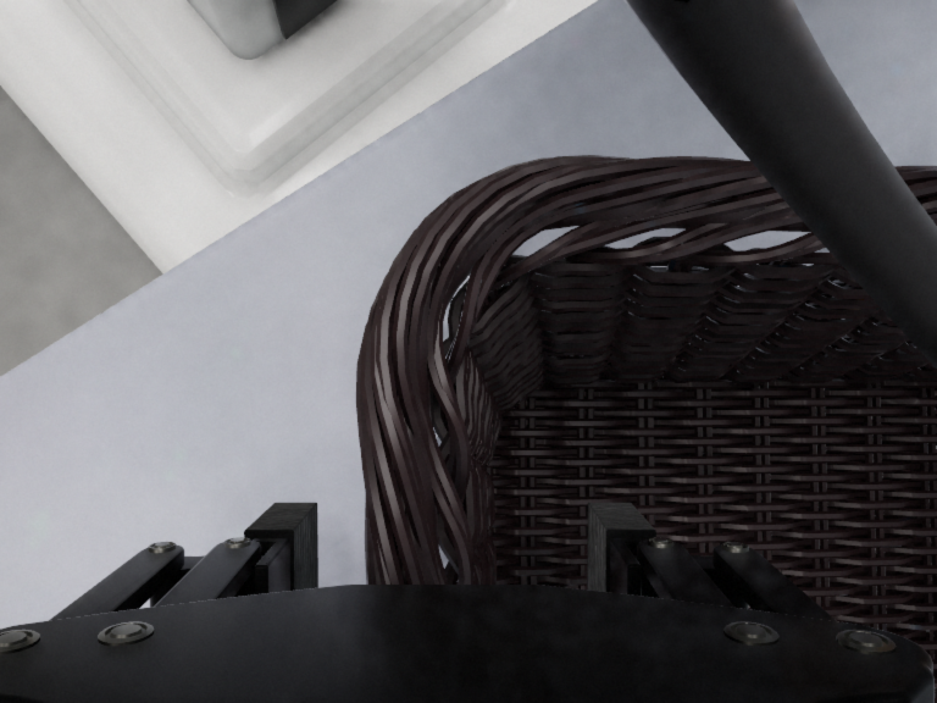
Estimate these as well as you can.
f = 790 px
As shown by the wrist cam, the gripper reaches point (228, 271) in aim by moving up.
The hand is nearer to either point (541, 38) or point (95, 482), and that one is point (95, 482).
For alignment with point (228, 271), the direction of travel is left.
Along where the gripper points, the separation between its tips and point (228, 271) is 95 mm.
